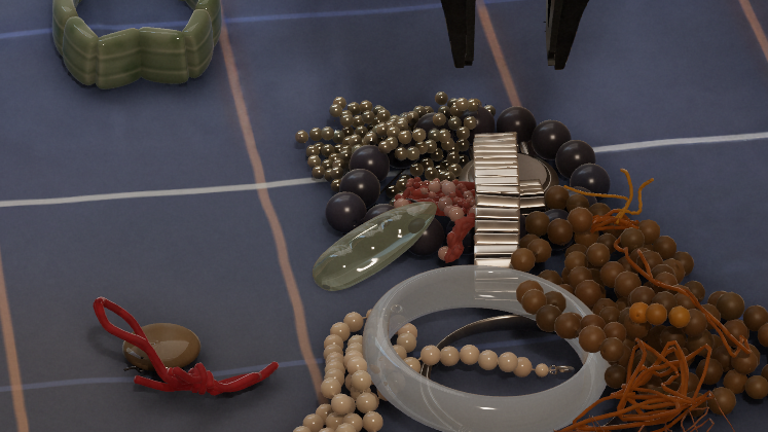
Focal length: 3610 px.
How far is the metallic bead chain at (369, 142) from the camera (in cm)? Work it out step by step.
Actual size: about 5.2 cm
Endpoints: (309, 145), (466, 138)
Size in pixels = sqrt((466 - 309)^2 + (145 - 138)^2) = 157 px
Distance from the camera = focal length * actual size / size in pixels = 3610 * 5.2 / 157 = 119.6 cm
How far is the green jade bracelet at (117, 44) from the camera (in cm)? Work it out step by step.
Actual size: about 5.4 cm
Endpoints: (55, 44), (215, 44)
Size in pixels = 215 - 55 = 160 px
Distance from the camera = focal length * actual size / size in pixels = 3610 * 5.4 / 160 = 121.8 cm
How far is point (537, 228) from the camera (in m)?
1.14
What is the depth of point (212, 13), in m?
1.23
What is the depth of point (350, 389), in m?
1.09
